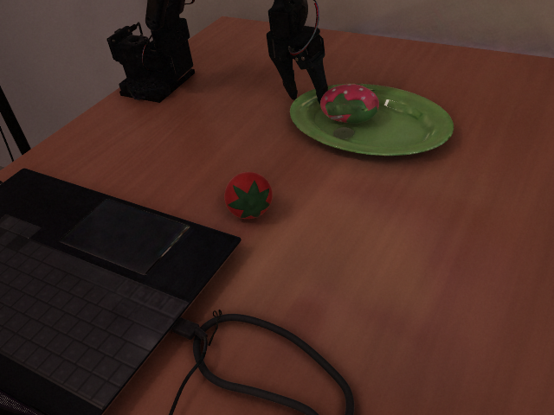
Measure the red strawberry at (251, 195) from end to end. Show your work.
Real size: about 5.3 cm
Edge pixels: (224, 195), (272, 195)
Size in the image = 272 - 224 = 48 px
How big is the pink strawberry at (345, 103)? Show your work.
Real size: about 7.7 cm
Edge pixels: (320, 103), (378, 103)
Size in the image = 378 - 320 = 58 px
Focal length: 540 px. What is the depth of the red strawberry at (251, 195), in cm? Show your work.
Depth = focal length * real size / size in the image = 540 * 5.3 / 48 = 59.6 cm
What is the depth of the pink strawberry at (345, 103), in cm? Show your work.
Depth = focal length * real size / size in the image = 540 * 7.7 / 58 = 71.7 cm
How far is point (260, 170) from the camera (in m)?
0.677
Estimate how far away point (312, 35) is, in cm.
67.9
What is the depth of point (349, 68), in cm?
85.4
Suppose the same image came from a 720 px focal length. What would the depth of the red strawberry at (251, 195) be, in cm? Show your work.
Depth = focal length * real size / size in the image = 720 * 5.3 / 48 = 79.5 cm
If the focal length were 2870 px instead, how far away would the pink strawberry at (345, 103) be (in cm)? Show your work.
Depth = focal length * real size / size in the image = 2870 * 7.7 / 58 = 381.0 cm
